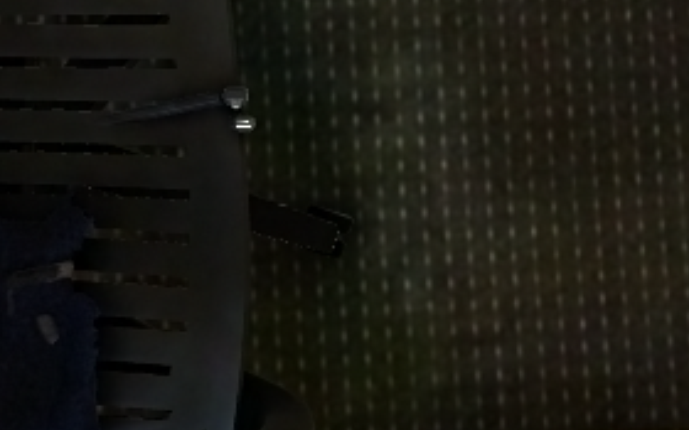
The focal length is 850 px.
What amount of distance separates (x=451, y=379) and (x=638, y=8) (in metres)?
0.452

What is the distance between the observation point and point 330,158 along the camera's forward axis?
91.7 cm

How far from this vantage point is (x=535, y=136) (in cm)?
92.5

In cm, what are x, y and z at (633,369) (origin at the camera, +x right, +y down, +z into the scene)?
(31.1, 16.3, 94.9)

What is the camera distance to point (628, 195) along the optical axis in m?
0.935

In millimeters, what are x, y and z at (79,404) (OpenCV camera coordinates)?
(-144, 101, 481)

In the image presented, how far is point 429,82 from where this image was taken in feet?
3.004

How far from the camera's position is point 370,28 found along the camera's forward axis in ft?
2.980

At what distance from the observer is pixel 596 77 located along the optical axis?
924mm

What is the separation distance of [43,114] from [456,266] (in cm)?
53.0

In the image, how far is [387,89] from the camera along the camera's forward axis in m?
0.914

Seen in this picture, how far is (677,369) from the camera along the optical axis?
951 millimetres

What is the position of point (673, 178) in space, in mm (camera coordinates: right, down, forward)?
(359, -42, 936)

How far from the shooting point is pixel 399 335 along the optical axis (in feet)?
3.065
